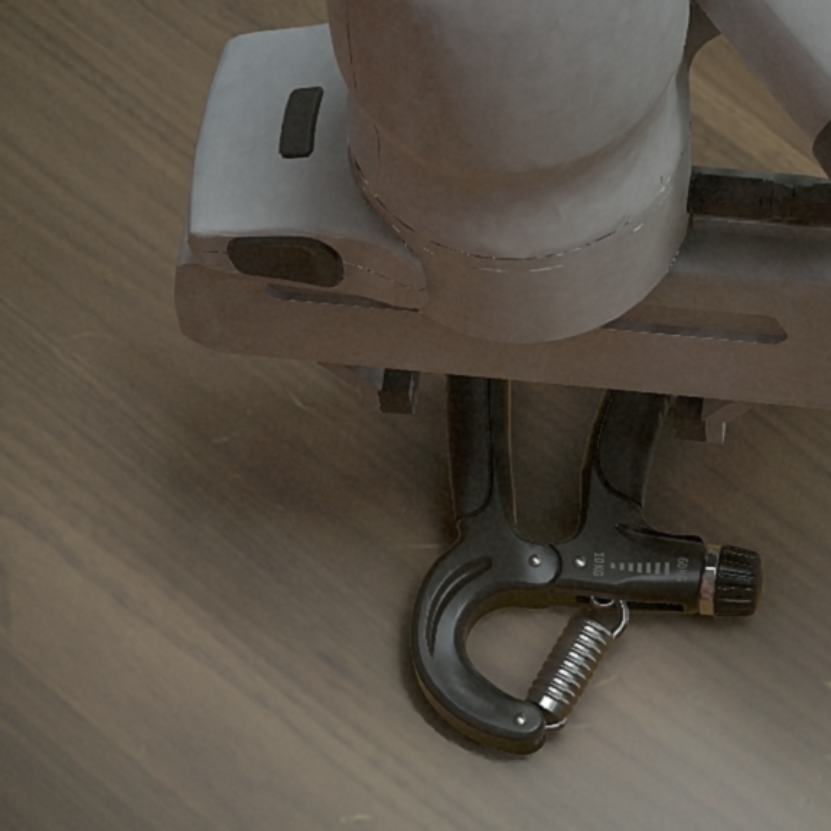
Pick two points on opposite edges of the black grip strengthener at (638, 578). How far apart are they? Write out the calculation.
Actual span: about 9.6 cm
Edges: (437, 559), (762, 590)
Span in pixels = sqrt((762 - 437)^2 + (590 - 559)^2) = 326 px
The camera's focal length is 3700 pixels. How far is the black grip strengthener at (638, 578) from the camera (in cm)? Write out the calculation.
Depth = focal length * actual span / span in pixels = 3700 * 9.6 / 326 = 109.0 cm
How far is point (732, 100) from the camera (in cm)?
117.7
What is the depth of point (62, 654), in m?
1.10
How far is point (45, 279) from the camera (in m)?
1.16
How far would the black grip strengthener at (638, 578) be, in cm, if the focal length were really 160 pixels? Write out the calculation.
Depth = focal length * actual span / span in pixels = 160 * 9.6 / 326 = 4.7 cm
